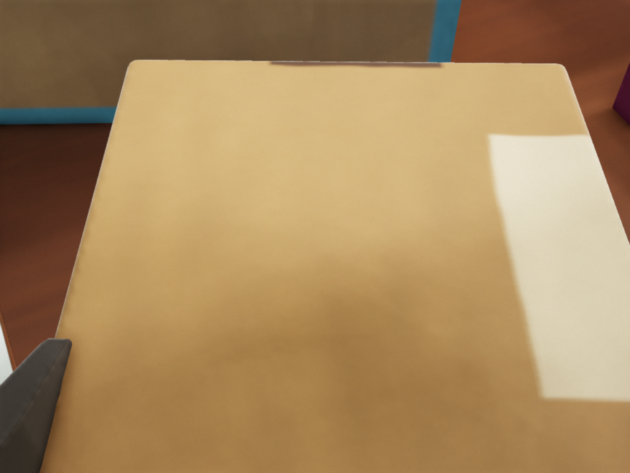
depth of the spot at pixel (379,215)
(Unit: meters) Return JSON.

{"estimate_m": 0.112}

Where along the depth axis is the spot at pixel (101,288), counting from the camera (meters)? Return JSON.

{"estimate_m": 0.103}

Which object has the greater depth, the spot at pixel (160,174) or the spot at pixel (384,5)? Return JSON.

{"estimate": "spot at pixel (384,5)"}

